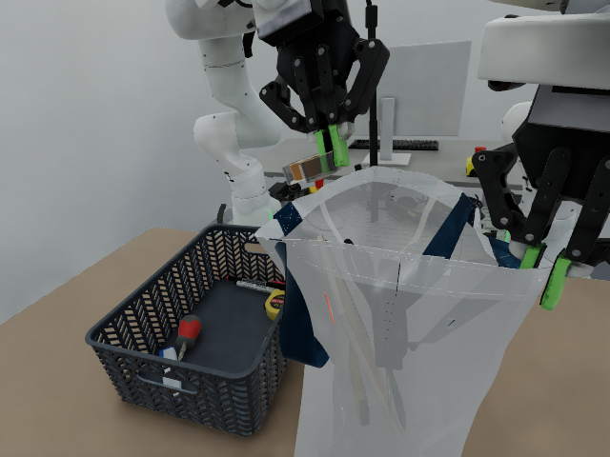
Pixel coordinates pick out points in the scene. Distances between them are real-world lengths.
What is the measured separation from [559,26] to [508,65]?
0.84 inches

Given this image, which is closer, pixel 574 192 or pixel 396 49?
pixel 574 192

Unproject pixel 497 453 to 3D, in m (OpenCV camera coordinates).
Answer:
(0.210, 0.246, 0.366)

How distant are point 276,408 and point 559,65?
1.460 ft

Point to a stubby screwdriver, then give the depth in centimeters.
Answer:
(185,334), 51.7 centimeters

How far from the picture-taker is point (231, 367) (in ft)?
1.622

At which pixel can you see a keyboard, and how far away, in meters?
(404,145), 1.593 meters

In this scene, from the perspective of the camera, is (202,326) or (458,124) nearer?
(202,326)

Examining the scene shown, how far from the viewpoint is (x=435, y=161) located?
140.3cm

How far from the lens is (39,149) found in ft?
5.424

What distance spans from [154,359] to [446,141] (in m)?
1.665

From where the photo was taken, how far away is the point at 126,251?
2.725 feet

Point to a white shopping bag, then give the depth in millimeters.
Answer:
(424,380), 230 millimeters

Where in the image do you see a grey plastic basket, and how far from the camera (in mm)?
(233, 353), 516 mm

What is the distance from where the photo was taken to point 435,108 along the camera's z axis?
1282 millimetres

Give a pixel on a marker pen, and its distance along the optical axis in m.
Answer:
(256, 282), 0.650 m

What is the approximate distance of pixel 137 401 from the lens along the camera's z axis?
0.437 meters

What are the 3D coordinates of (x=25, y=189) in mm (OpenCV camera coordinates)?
(-1347, -186, 1613)

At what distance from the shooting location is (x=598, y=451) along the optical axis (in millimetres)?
360

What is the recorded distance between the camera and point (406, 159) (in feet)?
4.642

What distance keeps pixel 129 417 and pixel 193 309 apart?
0.200 metres

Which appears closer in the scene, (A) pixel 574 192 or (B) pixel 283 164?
(A) pixel 574 192
